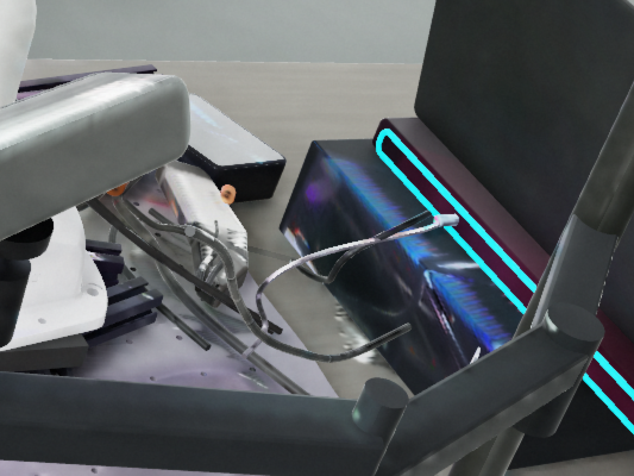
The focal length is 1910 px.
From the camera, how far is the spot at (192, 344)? 1.36 m
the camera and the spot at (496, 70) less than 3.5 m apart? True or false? true
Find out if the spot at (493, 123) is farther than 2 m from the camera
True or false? false
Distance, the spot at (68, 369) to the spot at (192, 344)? 0.12 m
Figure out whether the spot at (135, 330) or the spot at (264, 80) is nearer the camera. the spot at (135, 330)
